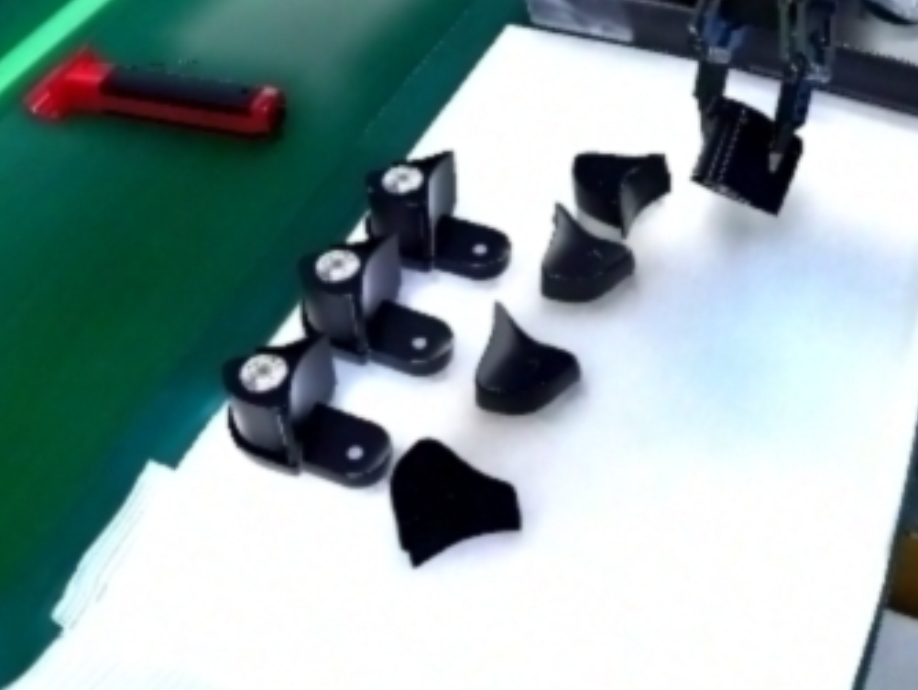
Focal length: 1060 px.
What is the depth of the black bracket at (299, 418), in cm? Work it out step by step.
Actual span ≈ 9.2 cm
Edges: (255, 346), (338, 483)
Span in pixels = √((338 − 255)² + (483 − 346)²) = 160 px
Distance = focal length × actual span / span in pixels = 1060 × 9.2 / 160 = 61.0 cm
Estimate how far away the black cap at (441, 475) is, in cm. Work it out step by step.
Actual span ≈ 6.0 cm
Edges: (427, 437), (465, 538)
Span in pixels = √((465 − 427)² + (538 − 437)²) = 108 px
Distance = focal length × actual span / span in pixels = 1060 × 6.0 / 108 = 58.9 cm
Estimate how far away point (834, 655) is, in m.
0.515
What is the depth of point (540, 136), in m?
0.790
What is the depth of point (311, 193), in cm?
80.0
